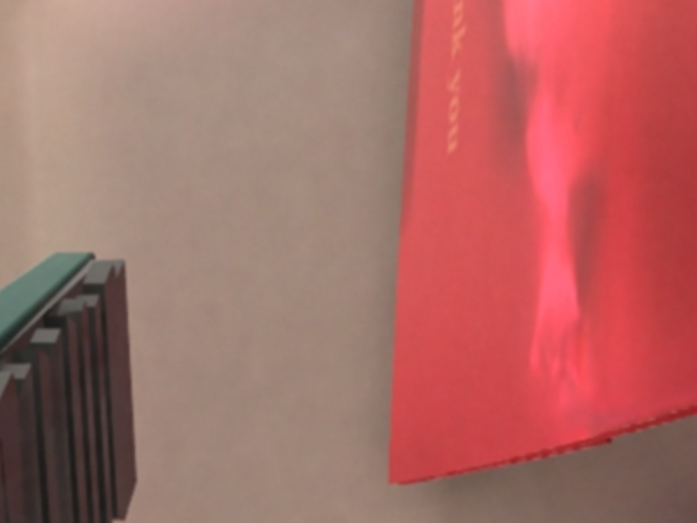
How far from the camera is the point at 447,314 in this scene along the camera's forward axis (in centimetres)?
22.5

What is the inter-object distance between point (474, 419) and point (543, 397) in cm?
2.4

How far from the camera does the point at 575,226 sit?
18.2 centimetres

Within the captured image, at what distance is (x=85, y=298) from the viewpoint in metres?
0.128

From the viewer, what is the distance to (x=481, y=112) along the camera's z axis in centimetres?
22.0

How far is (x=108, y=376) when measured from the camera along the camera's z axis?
0.435ft

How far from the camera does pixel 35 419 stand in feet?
0.360

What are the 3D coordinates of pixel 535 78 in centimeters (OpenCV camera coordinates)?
(2.7, -2.6, 20.0)

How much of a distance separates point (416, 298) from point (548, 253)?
0.051 metres

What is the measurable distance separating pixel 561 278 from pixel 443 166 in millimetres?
53

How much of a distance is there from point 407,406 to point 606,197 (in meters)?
0.075

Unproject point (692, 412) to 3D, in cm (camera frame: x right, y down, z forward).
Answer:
(3.8, 1.7, 15.3)

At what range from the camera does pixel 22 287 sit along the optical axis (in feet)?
0.418

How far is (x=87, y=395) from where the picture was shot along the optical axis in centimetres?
12.5

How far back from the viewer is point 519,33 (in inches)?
8.18

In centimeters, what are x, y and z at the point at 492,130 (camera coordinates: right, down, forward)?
(2.2, -2.0, 21.5)
